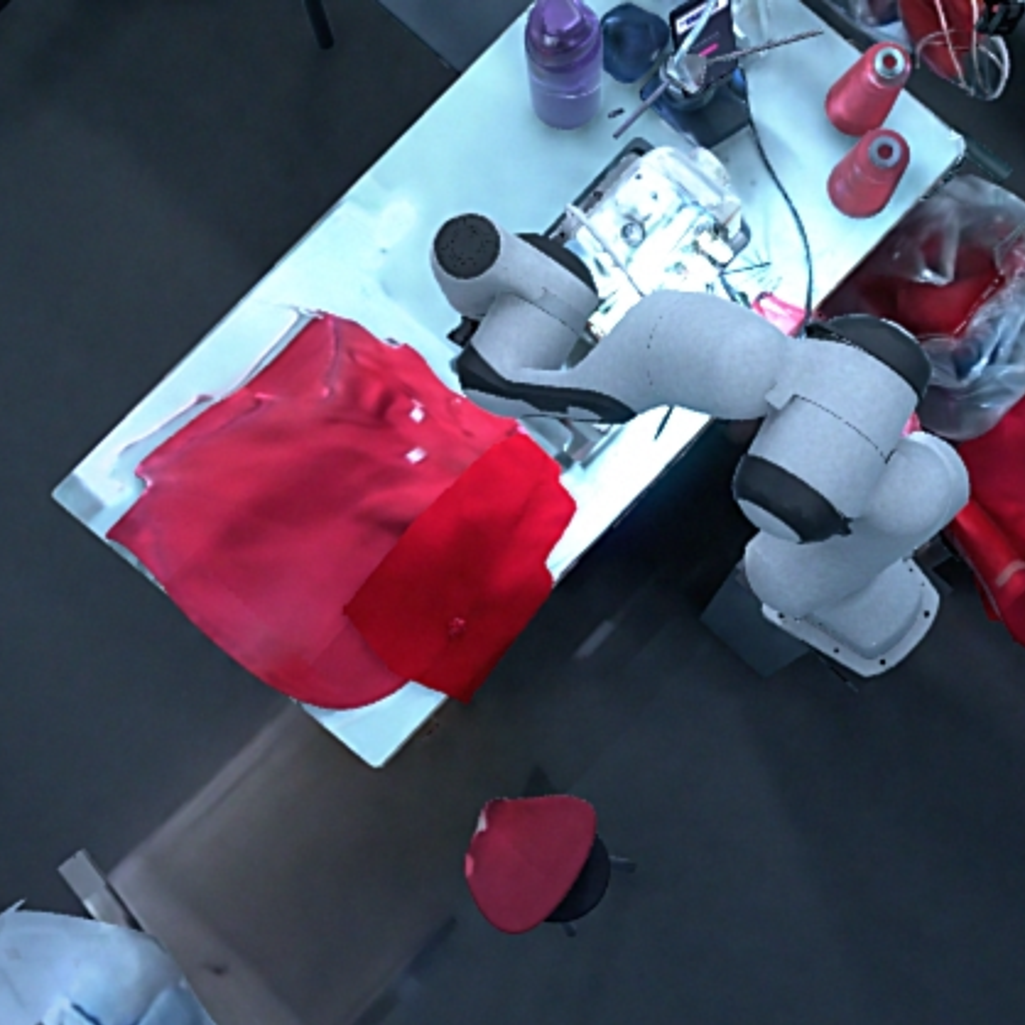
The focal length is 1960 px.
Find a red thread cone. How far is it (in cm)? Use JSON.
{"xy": [857, 182], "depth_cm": 234.5}
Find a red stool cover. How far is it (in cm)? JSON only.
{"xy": [533, 852], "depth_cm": 266.4}
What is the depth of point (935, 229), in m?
2.59
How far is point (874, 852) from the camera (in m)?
3.08
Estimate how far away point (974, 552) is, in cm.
262.2
